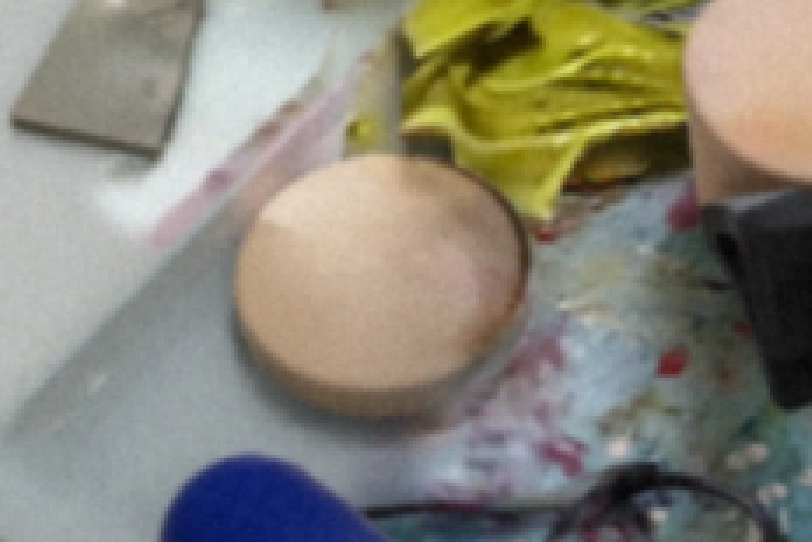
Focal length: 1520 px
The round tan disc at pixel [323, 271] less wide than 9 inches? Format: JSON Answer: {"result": true}
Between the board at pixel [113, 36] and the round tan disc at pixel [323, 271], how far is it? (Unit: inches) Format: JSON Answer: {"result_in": 7.4}
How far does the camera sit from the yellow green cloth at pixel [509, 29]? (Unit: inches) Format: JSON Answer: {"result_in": 23.5}
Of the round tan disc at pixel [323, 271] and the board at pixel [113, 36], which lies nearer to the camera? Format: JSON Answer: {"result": "round tan disc"}
